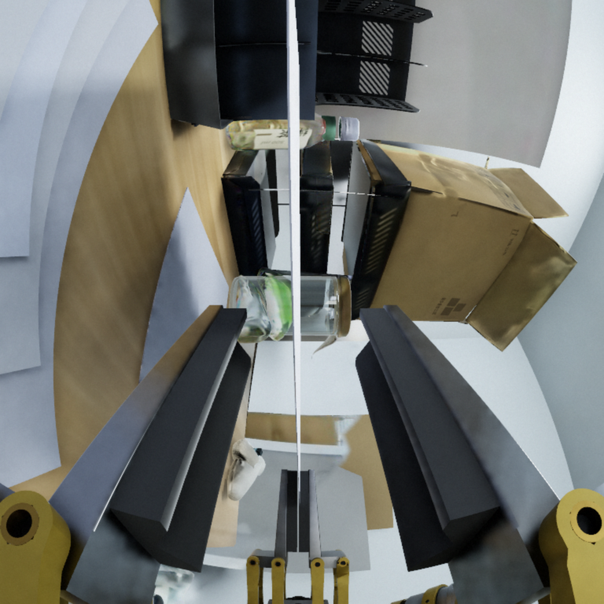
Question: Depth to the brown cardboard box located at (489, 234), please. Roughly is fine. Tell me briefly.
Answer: The depth is 45 cm.

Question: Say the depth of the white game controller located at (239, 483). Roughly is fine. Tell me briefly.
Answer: Somewhere near 38 cm.

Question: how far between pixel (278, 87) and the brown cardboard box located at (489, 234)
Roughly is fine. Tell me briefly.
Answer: They're about 43 cm apart.

